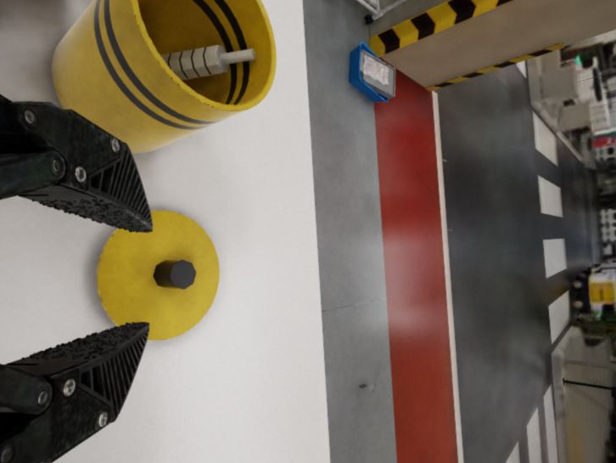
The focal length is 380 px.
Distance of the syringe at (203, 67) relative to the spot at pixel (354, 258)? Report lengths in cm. 167.5 cm
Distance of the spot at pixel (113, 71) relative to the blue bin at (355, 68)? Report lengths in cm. 189.8 cm
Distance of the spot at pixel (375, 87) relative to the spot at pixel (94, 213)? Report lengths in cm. 201.6 cm
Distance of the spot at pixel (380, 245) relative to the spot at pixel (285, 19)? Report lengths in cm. 174.8 cm
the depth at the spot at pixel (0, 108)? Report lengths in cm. 9.8 cm
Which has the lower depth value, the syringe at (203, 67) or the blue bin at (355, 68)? the syringe
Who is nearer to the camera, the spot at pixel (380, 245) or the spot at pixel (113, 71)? the spot at pixel (113, 71)
